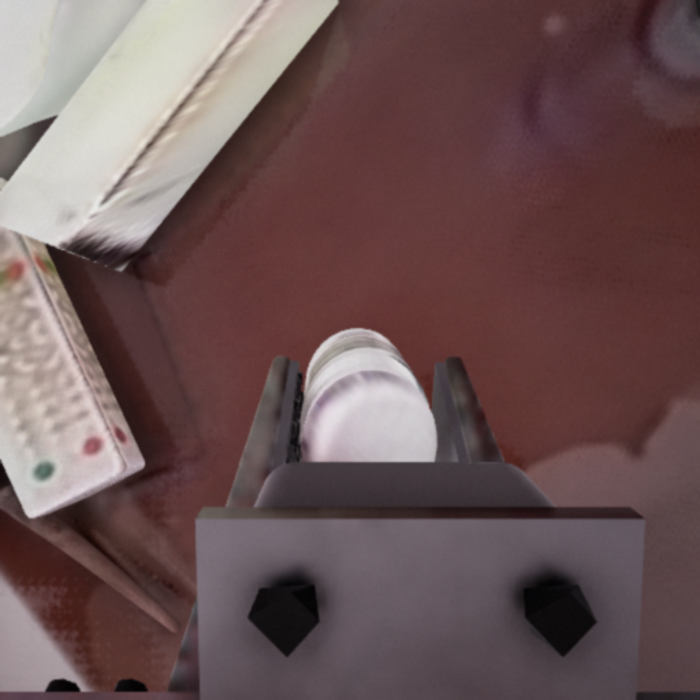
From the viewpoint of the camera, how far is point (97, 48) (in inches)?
8.37

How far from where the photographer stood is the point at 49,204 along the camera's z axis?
0.698 feet

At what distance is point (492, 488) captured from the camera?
46 mm

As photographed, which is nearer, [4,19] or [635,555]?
[635,555]

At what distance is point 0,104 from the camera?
206 mm

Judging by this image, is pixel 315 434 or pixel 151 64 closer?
pixel 315 434

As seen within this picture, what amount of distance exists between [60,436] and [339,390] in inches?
5.89

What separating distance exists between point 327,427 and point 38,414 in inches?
6.02

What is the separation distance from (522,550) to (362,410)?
0.084 metres

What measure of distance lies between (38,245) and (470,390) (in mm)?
200

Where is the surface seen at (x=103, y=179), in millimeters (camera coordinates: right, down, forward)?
(-86, -59, 211)

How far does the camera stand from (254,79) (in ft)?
0.777

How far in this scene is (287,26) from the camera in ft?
0.757

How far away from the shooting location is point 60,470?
0.222m

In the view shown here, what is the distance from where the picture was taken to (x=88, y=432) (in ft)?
0.734

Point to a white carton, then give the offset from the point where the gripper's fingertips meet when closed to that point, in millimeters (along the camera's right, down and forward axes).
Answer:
(126,138), offset (-82, -87, 59)

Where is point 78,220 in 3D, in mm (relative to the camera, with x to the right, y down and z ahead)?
(-95, -45, 211)

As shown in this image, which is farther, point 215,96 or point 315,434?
point 215,96
